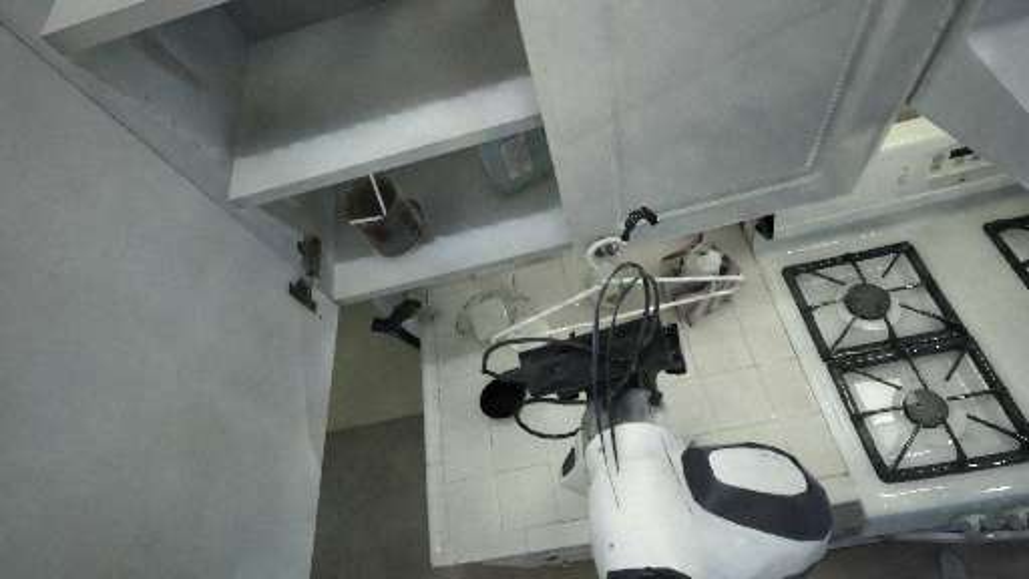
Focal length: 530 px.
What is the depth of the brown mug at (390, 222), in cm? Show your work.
Real size ≈ 11.8 cm
Edges: (353, 184), (413, 245)
Size in pixels = √((413 − 353)² + (245 − 184)²) = 86 px
Distance from the camera = focal length × real size / size in pixels = 530 × 11.8 / 86 = 72.7 cm
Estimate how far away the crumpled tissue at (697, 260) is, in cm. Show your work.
Real size ≈ 7.2 cm
Edges: (683, 260), (721, 260)
Size in pixels = 721 − 683 = 38 px
Distance from the camera = focal length × real size / size in pixels = 530 × 7.2 / 38 = 100.4 cm
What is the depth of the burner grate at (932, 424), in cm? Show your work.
Real size ≈ 23.7 cm
Edges: (918, 345), (942, 476)
Size in pixels = √((942 − 918)² + (476 − 345)²) = 133 px
Distance from the camera = focal length × real size / size in pixels = 530 × 23.7 / 133 = 94.4 cm
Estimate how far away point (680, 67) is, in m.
0.471
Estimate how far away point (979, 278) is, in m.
1.051
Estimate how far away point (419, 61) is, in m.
0.622
